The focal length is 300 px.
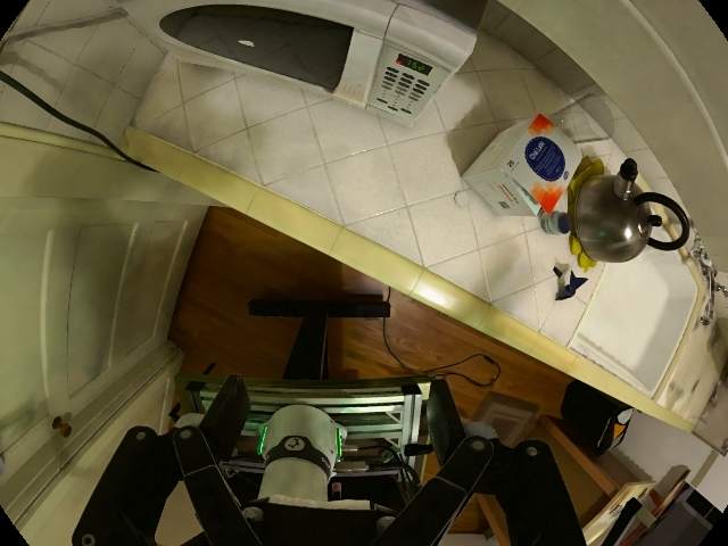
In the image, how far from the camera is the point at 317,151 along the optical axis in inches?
18.04

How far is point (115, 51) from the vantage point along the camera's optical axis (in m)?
0.27

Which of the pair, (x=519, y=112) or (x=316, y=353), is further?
(x=316, y=353)

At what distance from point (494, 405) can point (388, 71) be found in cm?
190.4

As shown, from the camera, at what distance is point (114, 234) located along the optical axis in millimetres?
678

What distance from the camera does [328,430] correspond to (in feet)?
1.69

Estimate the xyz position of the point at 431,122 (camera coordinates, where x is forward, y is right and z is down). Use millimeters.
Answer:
(463, 118, -262)

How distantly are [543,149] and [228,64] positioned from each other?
0.51 metres

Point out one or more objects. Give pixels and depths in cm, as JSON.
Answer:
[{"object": "steel kettle", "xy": [612, 223], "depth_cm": 40.9}, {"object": "tea box", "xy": [539, 164], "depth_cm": 34.6}]

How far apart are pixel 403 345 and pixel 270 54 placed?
1.41m

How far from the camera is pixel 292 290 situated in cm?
141.1

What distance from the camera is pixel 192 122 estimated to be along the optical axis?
0.43 meters

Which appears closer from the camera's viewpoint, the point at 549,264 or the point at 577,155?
the point at 577,155

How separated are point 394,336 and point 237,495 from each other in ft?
3.58

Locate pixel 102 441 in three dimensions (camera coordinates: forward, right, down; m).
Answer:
(0.665, -0.963, 0.623)

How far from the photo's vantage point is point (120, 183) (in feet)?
1.57

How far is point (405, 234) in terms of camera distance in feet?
1.62

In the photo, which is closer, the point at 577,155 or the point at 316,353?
the point at 577,155
